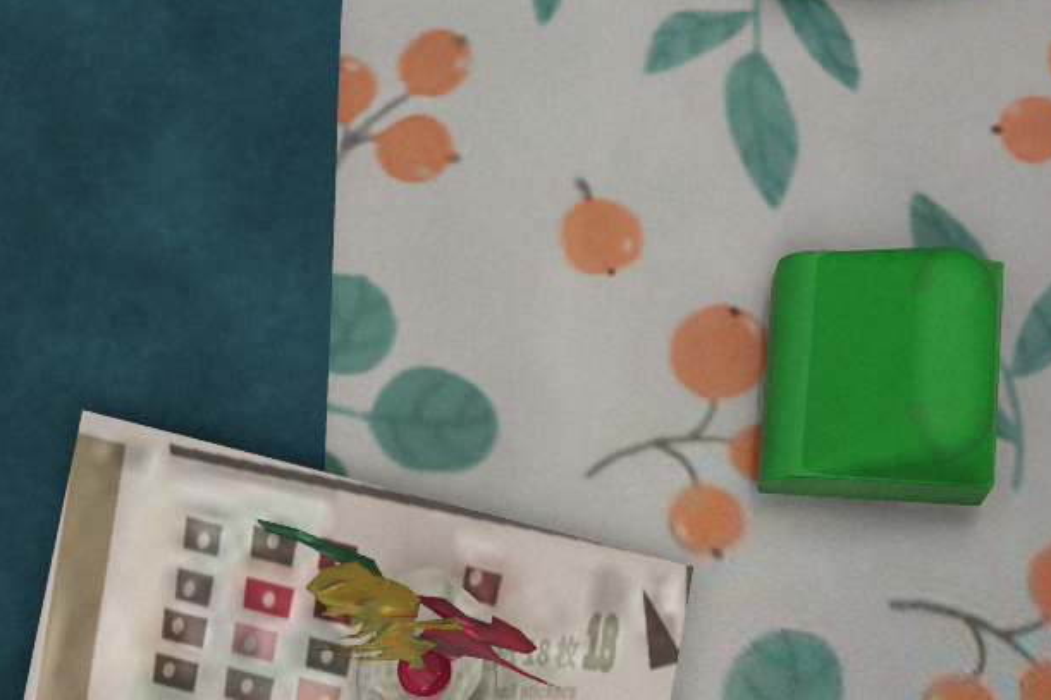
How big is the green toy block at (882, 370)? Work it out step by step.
Real size ≈ 7.5 cm
Endpoints: (875, 500), (889, 249)
Size in pixels = √((889 - 875)² + (500 - 249)²) = 251 px
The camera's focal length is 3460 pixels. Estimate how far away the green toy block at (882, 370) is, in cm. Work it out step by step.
Distance = focal length × real size / size in pixels = 3460 × 7.5 / 251 = 103.4 cm
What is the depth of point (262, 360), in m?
1.016
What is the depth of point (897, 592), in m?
1.007
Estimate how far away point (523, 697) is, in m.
0.990
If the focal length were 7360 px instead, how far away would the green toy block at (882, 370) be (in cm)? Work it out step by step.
Distance = focal length × real size / size in pixels = 7360 × 7.5 / 251 = 219.9 cm
